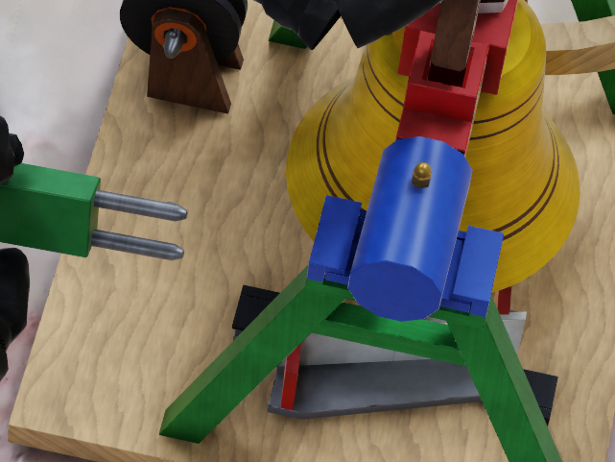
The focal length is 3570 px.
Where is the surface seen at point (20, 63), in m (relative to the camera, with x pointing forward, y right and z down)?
(1.210, -0.097, -0.057)

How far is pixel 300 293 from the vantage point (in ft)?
3.401

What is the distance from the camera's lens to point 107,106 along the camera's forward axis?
46.71 inches

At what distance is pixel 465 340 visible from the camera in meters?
1.038

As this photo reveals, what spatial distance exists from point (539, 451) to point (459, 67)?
0.136 meters

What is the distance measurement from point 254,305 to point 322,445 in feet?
0.171

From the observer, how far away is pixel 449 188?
0.999m

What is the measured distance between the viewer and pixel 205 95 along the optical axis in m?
1.183

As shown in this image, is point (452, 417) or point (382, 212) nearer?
point (382, 212)

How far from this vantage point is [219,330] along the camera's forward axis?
1.136 meters

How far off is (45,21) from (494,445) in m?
0.228

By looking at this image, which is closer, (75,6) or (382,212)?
(382,212)

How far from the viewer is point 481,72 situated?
1012 millimetres

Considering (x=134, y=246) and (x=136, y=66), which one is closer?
(x=134, y=246)

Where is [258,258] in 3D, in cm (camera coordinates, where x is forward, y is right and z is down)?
(115.4, -1.6, 0.9)

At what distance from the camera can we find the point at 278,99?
3.918ft

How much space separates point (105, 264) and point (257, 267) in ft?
0.161
